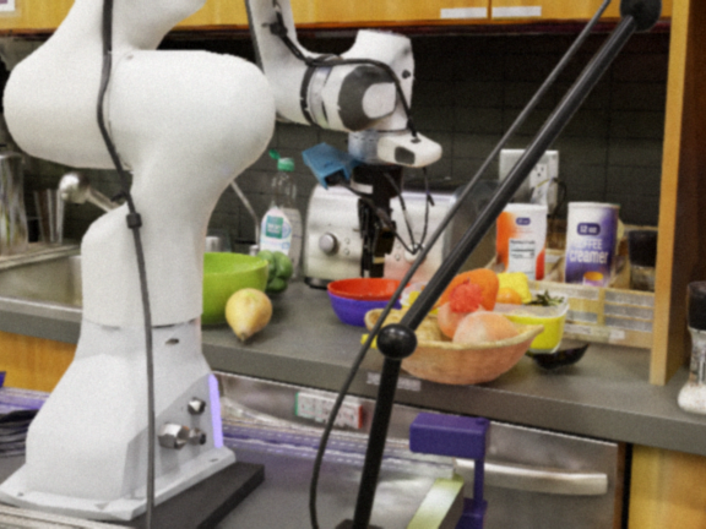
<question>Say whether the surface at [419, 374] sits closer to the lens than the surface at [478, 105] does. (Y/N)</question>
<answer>Y</answer>
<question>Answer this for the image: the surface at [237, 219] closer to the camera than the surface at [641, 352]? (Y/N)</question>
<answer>N</answer>
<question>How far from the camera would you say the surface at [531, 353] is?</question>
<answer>1.3 m</answer>
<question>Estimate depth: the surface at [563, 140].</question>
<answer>1.7 m</answer>
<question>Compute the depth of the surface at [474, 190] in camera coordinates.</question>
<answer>1.6 m</answer>
